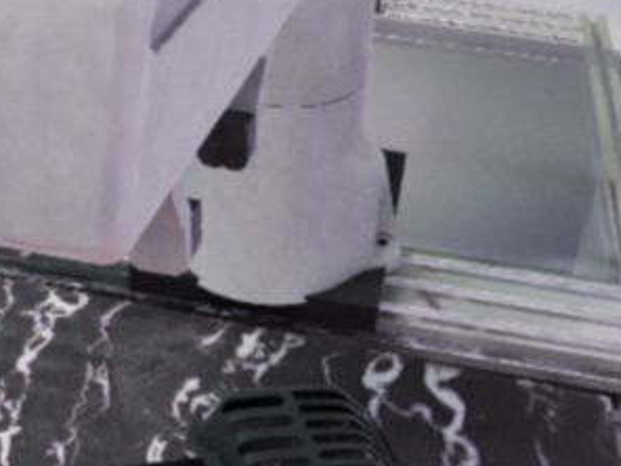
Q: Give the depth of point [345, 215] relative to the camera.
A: 68.1 cm.
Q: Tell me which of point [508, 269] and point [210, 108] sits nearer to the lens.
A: Point [210, 108].
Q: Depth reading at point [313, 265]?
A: 68.4 cm.
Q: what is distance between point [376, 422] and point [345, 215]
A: 13.7 cm.
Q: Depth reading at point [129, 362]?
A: 65.6 cm.
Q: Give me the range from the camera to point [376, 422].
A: 63.2 cm.
